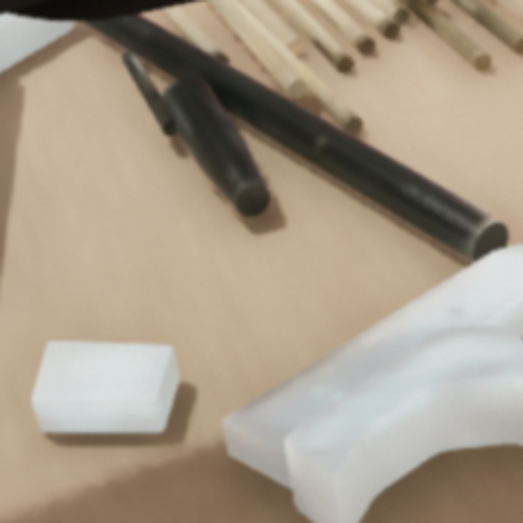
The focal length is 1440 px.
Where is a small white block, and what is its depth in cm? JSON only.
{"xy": [69, 392], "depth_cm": 23.4}
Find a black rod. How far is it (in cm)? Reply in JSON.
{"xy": [465, 219], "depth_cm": 25.9}
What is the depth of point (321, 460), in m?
0.204
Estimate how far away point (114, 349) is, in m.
0.242
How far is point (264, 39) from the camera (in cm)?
32.8
